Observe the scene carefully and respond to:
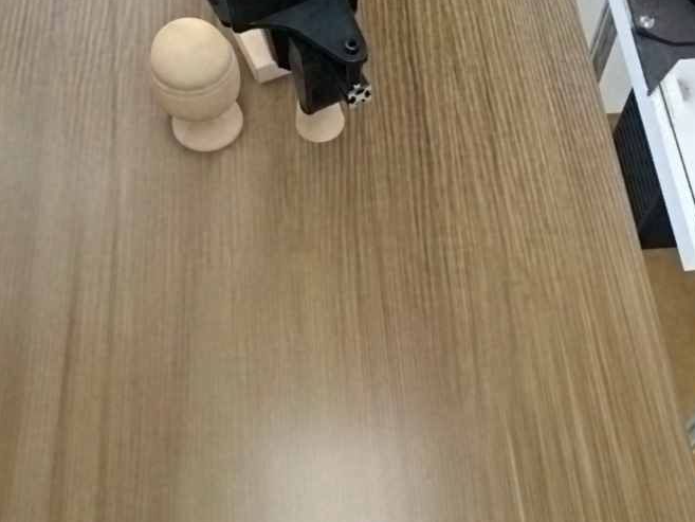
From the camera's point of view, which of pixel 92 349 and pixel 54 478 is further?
pixel 92 349

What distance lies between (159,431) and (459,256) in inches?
7.15

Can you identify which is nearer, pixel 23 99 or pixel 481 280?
pixel 481 280

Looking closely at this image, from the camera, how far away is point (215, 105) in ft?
1.526

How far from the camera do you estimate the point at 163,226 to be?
18.93 inches

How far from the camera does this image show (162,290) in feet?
1.515

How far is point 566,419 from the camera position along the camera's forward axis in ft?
1.391

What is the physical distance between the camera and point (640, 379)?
1.420ft

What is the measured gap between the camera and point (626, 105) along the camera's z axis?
106.2 centimetres

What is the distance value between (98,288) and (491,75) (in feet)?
0.869

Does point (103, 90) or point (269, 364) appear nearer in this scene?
point (269, 364)

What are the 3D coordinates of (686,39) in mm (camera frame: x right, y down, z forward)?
(217, -142, 546)

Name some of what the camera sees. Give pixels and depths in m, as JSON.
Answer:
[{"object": "wooden egg cup", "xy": [207, 131], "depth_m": 0.498}]

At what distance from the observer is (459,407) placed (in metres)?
0.428

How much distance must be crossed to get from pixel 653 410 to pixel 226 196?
0.836 feet

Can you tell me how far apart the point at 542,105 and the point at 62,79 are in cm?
29.5

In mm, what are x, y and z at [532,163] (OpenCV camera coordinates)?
(107, -56, 496)

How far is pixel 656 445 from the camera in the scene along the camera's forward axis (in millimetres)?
417
